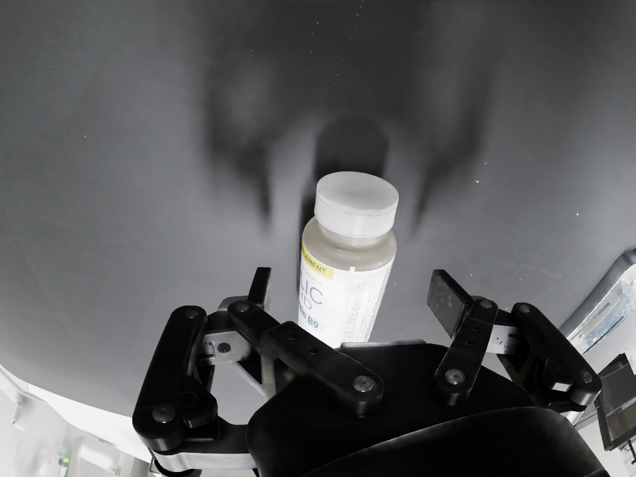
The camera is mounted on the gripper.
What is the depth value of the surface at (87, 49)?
Approximately 0.109 meters.

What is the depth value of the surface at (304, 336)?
Approximately 0.090 meters.

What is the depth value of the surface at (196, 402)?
Approximately 0.066 meters.

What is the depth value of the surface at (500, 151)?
Approximately 0.164 meters.

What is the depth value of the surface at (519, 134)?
Approximately 0.157 meters.

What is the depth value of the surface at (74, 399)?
Approximately 0.356 meters.

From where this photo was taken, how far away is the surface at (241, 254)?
Approximately 0.197 meters.

